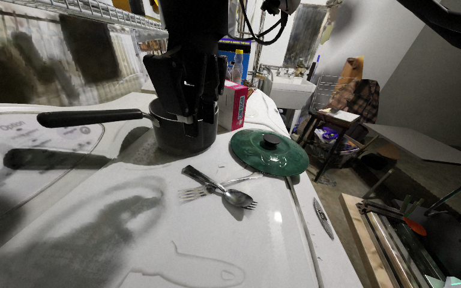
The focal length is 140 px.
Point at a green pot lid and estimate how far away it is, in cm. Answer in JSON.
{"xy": [261, 151], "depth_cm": 37.3}
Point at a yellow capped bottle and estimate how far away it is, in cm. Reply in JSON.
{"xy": [238, 65], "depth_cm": 68.3}
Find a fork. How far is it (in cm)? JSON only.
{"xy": [211, 188], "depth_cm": 28.7}
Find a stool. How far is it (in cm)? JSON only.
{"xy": [349, 119], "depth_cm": 122.3}
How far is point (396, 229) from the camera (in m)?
0.392
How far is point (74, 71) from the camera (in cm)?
54.1
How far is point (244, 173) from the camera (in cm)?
33.4
